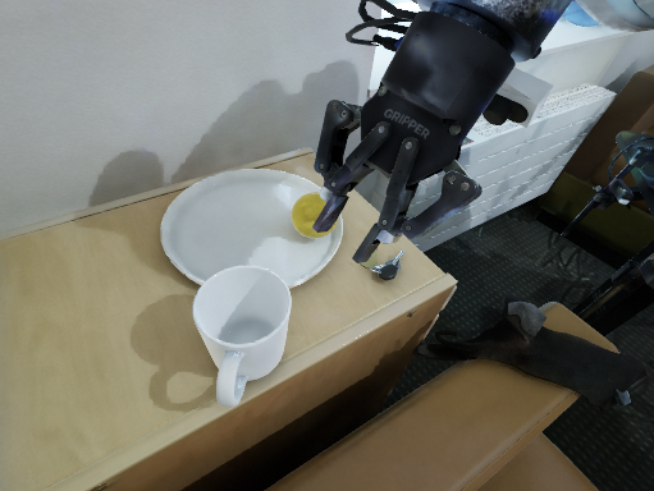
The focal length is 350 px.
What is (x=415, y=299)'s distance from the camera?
460 mm

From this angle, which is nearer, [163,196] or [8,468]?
[8,468]

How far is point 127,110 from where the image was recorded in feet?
1.819

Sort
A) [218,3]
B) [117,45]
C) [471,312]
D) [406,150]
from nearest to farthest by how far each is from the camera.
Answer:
1. [406,150]
2. [117,45]
3. [218,3]
4. [471,312]

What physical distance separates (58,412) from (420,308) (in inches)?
16.96

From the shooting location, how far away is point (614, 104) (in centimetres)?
137.6

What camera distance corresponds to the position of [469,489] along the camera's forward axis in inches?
14.01

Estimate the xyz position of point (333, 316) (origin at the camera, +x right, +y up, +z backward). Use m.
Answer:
(0.007, -0.090, -0.434)

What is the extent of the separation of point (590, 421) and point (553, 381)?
37.84 inches

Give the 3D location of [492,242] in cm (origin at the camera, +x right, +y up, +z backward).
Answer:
(75.8, 1.1, -164.9)

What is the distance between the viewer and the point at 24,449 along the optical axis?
29.4 centimetres

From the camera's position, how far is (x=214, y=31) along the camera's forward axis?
0.560 meters

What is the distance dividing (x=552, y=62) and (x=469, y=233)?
72.4 centimetres

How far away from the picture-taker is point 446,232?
4.355 ft

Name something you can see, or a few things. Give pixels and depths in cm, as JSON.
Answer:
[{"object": "black sock", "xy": [607, 371], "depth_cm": 44.7}, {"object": "white mug", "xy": [251, 326], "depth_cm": 40.1}]

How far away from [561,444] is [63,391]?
1299 mm

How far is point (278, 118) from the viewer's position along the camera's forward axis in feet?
2.394

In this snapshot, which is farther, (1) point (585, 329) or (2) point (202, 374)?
(1) point (585, 329)
